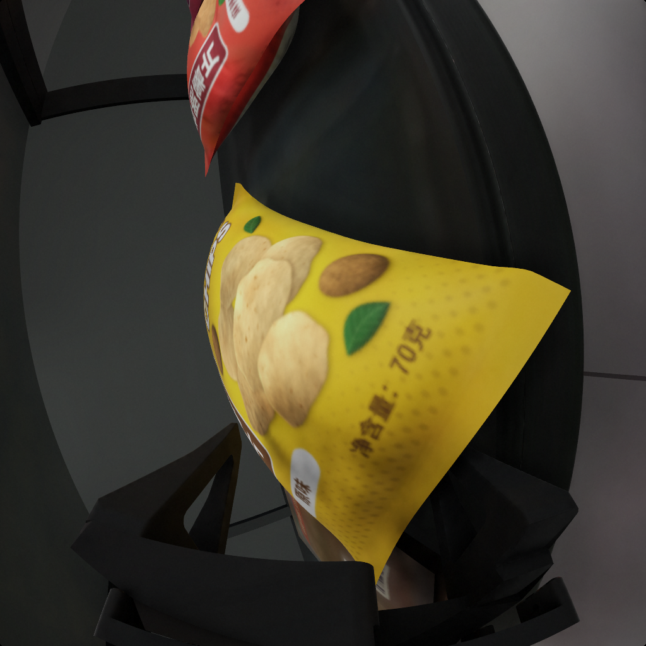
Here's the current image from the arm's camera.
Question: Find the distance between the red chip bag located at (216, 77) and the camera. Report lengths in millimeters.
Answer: 158

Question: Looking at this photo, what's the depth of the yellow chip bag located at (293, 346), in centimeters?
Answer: 10.6

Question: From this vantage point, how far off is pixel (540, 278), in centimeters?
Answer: 6.3

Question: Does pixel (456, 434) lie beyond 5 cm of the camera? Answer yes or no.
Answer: Yes

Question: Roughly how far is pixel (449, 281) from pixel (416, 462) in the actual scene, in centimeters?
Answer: 6.0

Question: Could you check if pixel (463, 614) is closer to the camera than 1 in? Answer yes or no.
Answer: No

